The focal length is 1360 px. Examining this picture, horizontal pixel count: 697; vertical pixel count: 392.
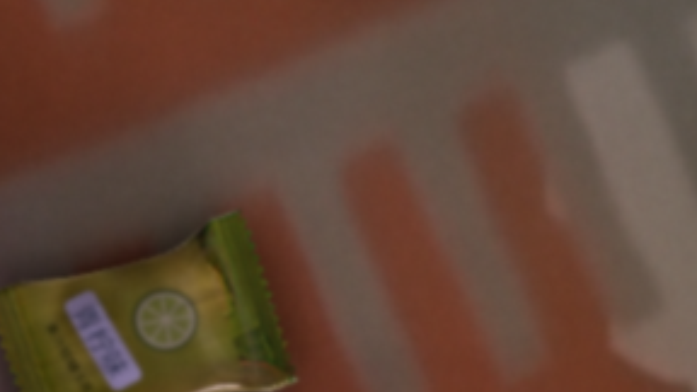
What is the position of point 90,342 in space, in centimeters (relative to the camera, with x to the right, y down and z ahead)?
(-4.3, 2.5, 23.2)

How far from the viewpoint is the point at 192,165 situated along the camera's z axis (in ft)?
0.80

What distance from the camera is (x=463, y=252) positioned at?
24.4 centimetres

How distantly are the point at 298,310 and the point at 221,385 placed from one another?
0.02 m

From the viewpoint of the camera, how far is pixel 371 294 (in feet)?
0.80

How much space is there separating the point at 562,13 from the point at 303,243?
63 mm

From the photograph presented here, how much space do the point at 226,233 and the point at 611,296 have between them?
70mm

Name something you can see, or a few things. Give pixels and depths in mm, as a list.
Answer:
- olive green candy packet [209, 320]: 233 mm

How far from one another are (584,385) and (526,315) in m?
0.02

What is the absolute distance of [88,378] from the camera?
0.764 feet

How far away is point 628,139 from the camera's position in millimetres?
245

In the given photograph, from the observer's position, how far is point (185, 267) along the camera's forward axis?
23.3cm

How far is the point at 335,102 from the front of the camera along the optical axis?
0.803 feet

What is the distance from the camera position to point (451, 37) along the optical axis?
245 mm

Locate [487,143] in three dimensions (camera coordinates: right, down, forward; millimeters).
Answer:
(25, -9, 244)
